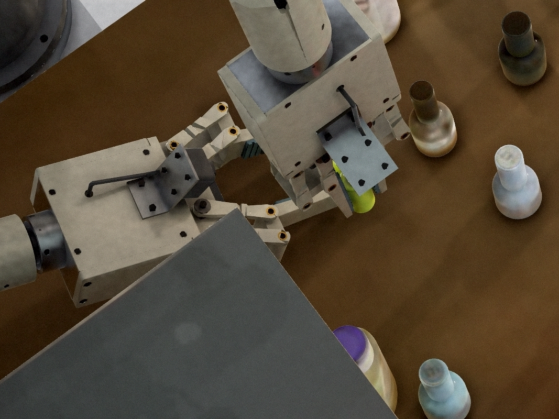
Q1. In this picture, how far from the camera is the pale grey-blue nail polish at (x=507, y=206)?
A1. around 1.29 m

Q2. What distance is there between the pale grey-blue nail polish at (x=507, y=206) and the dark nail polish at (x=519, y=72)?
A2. around 0.09 m

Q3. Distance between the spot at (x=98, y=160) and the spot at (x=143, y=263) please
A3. around 0.07 m

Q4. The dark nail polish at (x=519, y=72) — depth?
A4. around 1.32 m

